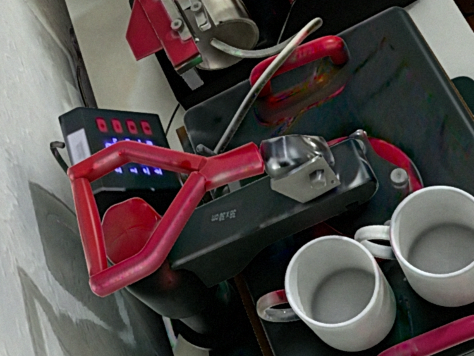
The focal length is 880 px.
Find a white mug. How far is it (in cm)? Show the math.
Position in the image: (318, 272)
Opposite edges: (316, 334), (354, 240)
Span in the image = sqrt((354 - 316)^2 + (334 - 240)^2) = 101 px
True span: about 9.0 cm
Depth = focal length * true span / span in the image = 880 * 9.0 / 101 = 78.4 cm
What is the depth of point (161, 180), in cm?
91.6
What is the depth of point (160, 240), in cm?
73.4
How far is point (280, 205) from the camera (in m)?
0.817
